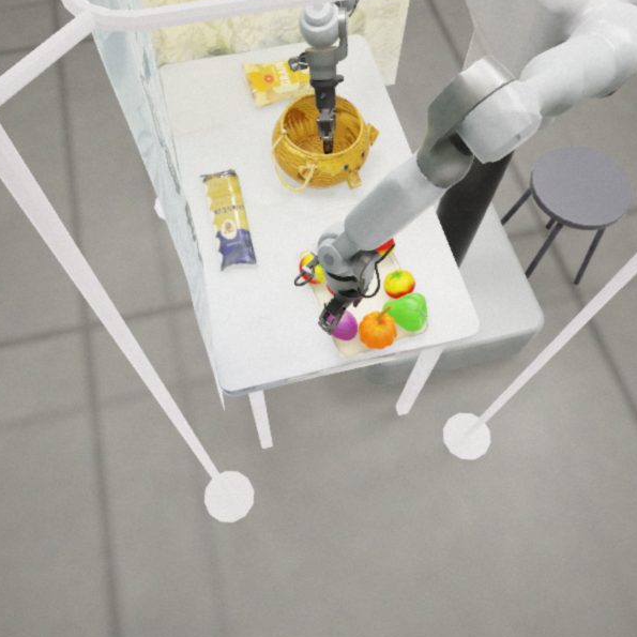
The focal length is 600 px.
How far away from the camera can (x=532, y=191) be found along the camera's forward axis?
6.235 feet

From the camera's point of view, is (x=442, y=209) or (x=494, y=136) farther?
(x=442, y=209)

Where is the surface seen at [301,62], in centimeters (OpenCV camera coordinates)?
(-3.7, -56.0, 130.3)

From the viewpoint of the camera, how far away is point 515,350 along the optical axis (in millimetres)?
2027

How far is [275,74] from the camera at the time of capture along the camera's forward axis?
1649mm

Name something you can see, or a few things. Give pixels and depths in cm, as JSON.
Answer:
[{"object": "tomato", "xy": [405, 284], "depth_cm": 133.4}, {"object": "orange pumpkin", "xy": [376, 324], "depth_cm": 130.4}, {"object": "stool", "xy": [603, 197], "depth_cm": 187.9}, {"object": "pasta packet", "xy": [232, 224], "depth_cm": 144.1}]

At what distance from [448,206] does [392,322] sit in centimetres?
47.0

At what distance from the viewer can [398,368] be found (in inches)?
74.10

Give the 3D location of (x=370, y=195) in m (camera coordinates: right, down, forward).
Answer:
(0.078, -0.183, 0.884)

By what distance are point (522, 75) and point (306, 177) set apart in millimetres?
684

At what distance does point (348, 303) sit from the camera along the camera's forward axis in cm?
120.3

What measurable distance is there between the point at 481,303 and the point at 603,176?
0.561 metres

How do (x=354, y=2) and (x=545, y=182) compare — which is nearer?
(x=354, y=2)

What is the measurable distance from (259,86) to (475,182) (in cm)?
64.6

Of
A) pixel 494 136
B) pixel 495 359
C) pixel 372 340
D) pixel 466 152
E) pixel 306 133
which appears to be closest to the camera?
pixel 494 136

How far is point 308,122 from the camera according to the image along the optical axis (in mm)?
1568

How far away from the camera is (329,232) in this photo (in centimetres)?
100.8

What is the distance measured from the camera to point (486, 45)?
1.156 meters
